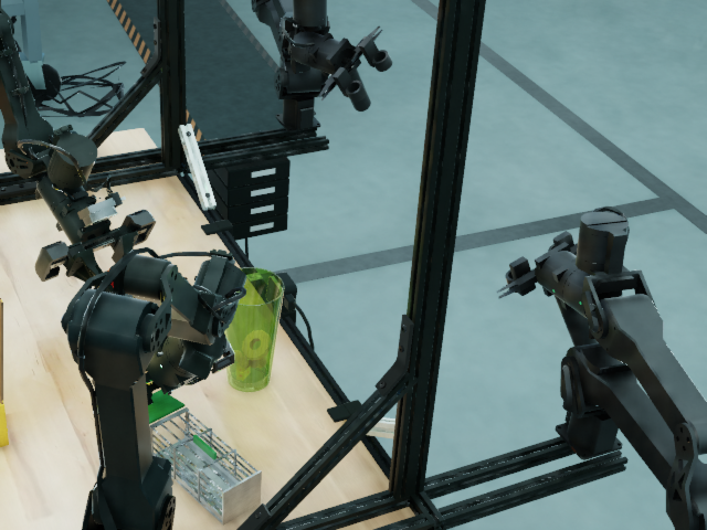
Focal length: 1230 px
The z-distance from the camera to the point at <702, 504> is 4.3 ft.
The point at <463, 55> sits 3.9 ft from the camera.
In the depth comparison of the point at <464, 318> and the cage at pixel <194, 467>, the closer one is the cage at pixel <194, 467>.
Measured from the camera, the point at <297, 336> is 5.9 ft away.
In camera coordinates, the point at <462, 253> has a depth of 11.5 ft.
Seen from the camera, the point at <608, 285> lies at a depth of 4.8 ft.
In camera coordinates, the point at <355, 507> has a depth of 4.9 ft.
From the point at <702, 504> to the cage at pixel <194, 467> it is 1.9 ft.
